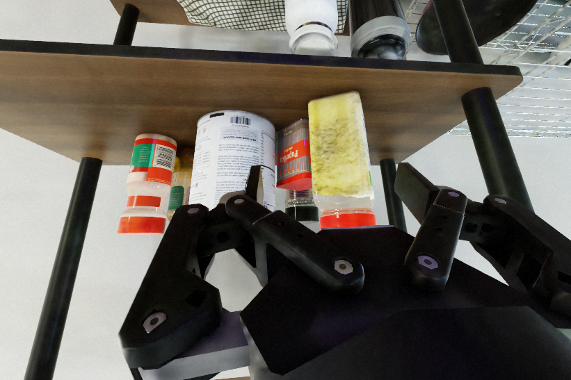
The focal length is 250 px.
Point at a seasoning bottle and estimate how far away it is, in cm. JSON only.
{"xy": [334, 191], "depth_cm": 23.1}
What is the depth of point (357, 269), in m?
0.07
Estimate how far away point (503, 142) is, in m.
0.24
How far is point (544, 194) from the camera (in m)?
0.67
